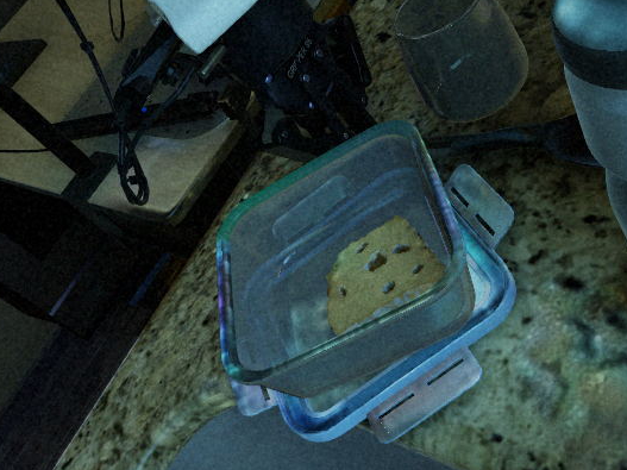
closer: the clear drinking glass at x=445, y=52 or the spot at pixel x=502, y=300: spot at pixel x=502, y=300
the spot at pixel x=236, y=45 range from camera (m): 0.474
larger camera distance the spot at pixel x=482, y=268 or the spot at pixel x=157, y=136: spot at pixel x=157, y=136
